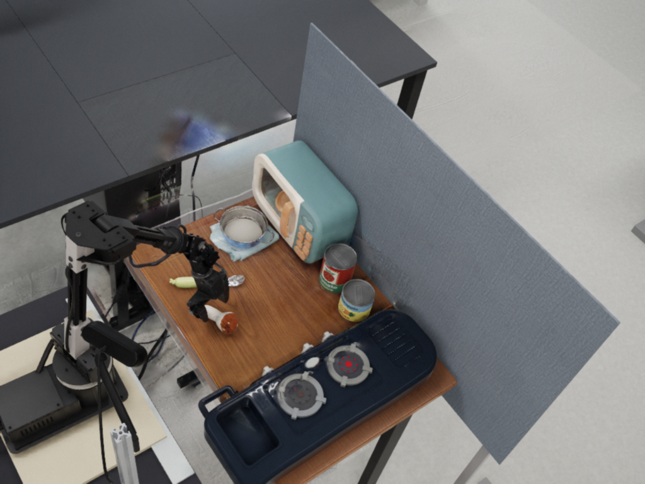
[request] Which is further into the scene, the dark blue toy stove near (264,430) or the light blue cloth near (216,228)?
[reply] the light blue cloth
[request] Figure out whether the red tomato sauce can near (330,280) or the spot at (3,35) is nearer the camera.
[reply] the red tomato sauce can near (330,280)
[request] Say the depth of the teal toy microwave near (297,177). Roughly is fine.
[reply] about 1.5 m
[request] Next: the spot at (4,66) or the yellow pineapple can near (358,316), which is closer to the camera?
[reply] the yellow pineapple can near (358,316)
[request] The spot at (303,389) — depth? Roughly is fine.
[reply] about 1.3 m
[request] What is the depth value of the spot at (559,242)? Roughly is fine.
[reply] about 2.6 m
